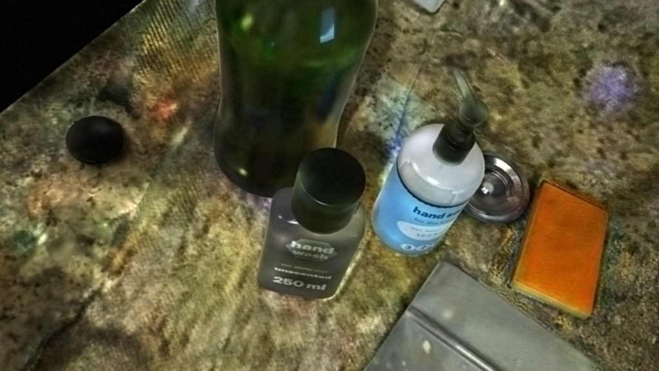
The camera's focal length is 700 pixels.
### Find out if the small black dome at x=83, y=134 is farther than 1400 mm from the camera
no

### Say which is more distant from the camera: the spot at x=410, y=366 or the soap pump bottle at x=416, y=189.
the spot at x=410, y=366

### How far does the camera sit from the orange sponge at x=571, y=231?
644 mm

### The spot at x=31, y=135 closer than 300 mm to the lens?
no

